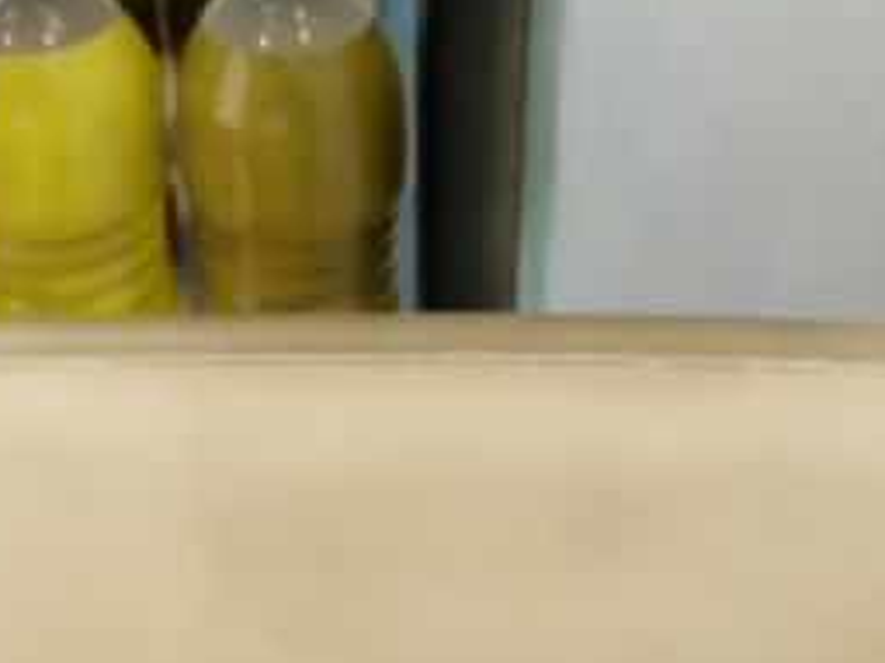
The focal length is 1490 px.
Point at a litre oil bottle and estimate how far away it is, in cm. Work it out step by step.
Location: (300, 74)
Edges: (177, 137), (412, 132)
Apparent size = √((412 − 177)² + (137 − 132)²) = 235 px
Actual size ≈ 7.5 cm
Depth = focal length × actual size ÷ apparent size = 1490 × 7.5 ÷ 235 = 47.6 cm
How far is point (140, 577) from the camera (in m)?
0.168
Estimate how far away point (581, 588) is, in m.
0.164
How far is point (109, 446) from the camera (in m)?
0.157
